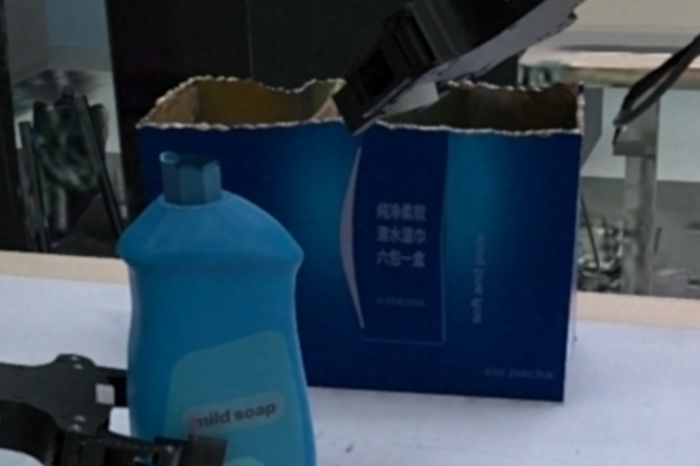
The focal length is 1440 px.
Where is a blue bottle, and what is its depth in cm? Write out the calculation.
Position in the image: (243, 263)
Endpoints: (127, 359), (299, 347)
Size in pixels = √((299 - 127)² + (359 - 347)²) = 172 px
True size ≈ 8.0 cm
Depth = focal length × true size / size in pixels = 1440 × 8.0 / 172 = 67.0 cm
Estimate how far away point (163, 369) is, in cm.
65.3
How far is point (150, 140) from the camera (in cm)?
83.1
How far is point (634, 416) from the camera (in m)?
0.827
